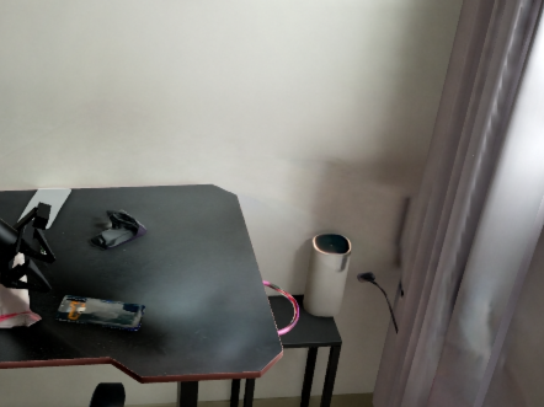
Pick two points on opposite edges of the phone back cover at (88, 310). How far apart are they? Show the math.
Physical size: about 15.8 cm
Edge pixels: (59, 306), (142, 318)
Size in pixels = sqrt((142 - 59)^2 + (318 - 306)^2) = 84 px
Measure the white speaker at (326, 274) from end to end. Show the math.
Physical size: about 20.7 cm
Edge pixels: (320, 315), (334, 233)
Size in pixels = sqrt((334 - 320)^2 + (315 - 233)^2) = 83 px
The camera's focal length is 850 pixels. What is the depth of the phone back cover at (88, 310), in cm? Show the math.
Depth = focal length * physical size / size in pixels = 850 * 15.8 / 84 = 159.9 cm
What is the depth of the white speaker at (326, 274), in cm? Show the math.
Depth = focal length * physical size / size in pixels = 850 * 20.7 / 83 = 212.0 cm
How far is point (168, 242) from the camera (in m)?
1.74
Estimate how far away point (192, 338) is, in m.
1.51
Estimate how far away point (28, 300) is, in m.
1.58
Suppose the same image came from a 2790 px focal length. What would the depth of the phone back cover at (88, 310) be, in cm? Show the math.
Depth = focal length * physical size / size in pixels = 2790 * 15.8 / 84 = 524.8 cm
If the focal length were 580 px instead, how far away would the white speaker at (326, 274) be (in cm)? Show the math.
Depth = focal length * physical size / size in pixels = 580 * 20.7 / 83 = 144.7 cm
